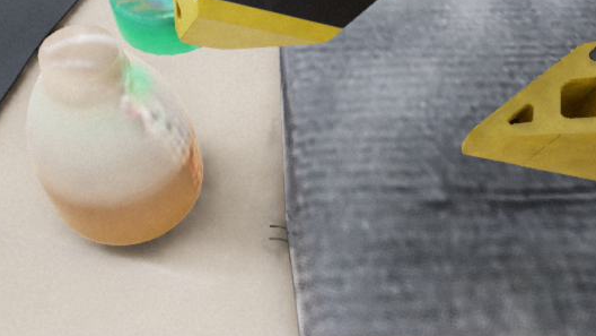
With the small squat bottle located at (81, 117) as zero, what's the depth of point (235, 131)? No need to be exact.
9 cm
Which one's further back, point (475, 11) or point (393, 182)?
point (475, 11)
What's the range from the camera to point (277, 333)? No need to be exact.
19 cm
Based on this photo, what's the distance between point (475, 11) and the small squat bottle located at (81, 117)? No need to be exact.
26 cm
What distance is point (315, 22) from the camera at? No need to be exact.
10 cm
depth from camera for point (531, 310)
No need to be exact.
20 cm
What's the camera depth reading for point (357, 268)? No need to be exact.
20 cm
